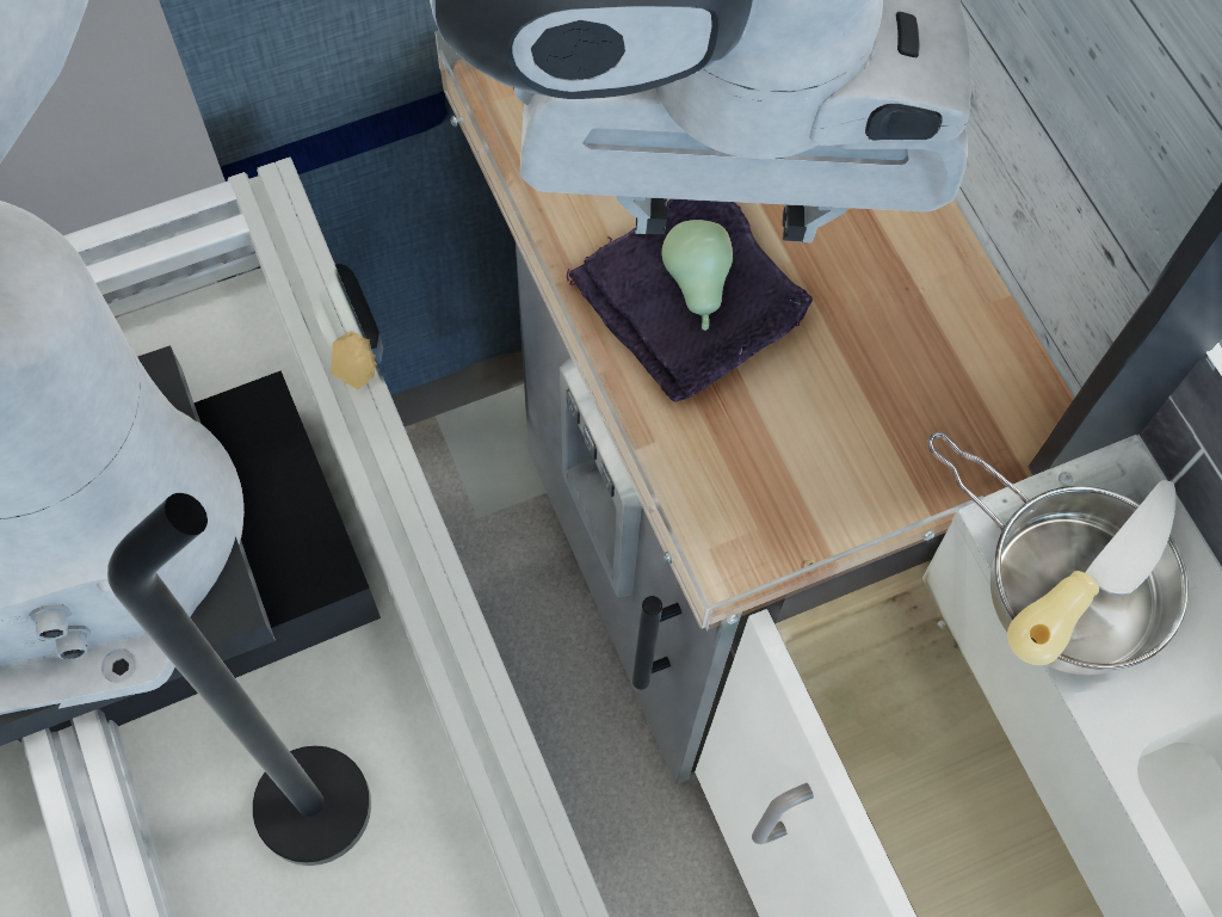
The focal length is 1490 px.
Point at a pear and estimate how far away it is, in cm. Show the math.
Pixel: (703, 252)
Endpoints: (679, 284), (732, 255)
Apparent span = √((732 - 679)² + (284 - 255)²) = 60 px
Real span ≈ 3.3 cm
Distance = focal length · real span / apparent span = 1490 · 3.3 / 60 = 82.0 cm
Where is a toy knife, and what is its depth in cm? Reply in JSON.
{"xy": [1044, 617], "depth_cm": 70.4}
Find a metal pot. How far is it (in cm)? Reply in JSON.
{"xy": [1020, 578], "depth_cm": 76.2}
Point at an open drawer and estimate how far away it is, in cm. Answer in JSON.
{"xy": [760, 799], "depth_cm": 100.8}
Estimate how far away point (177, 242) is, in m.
0.870
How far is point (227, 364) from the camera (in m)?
0.883
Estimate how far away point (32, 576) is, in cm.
65.4
